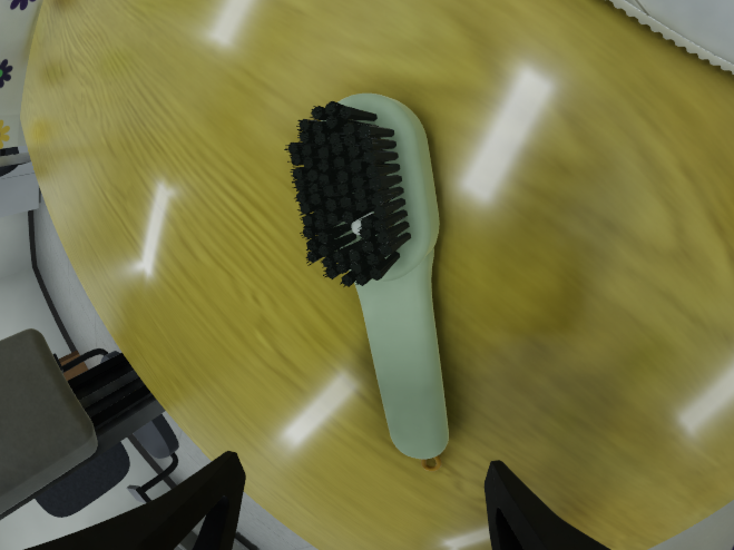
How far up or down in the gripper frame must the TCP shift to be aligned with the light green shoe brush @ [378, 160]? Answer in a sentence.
Nudge it 89 mm up.
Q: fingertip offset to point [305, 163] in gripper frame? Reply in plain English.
16 mm to the left, 89 mm up and 37 mm forward in the hand's frame.
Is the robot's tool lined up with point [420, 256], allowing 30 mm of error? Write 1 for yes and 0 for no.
0
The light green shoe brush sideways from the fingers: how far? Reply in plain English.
Roughly 6 mm to the right for the light green shoe brush.
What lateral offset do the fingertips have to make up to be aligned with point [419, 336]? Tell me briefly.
Should be 20 mm to the right.
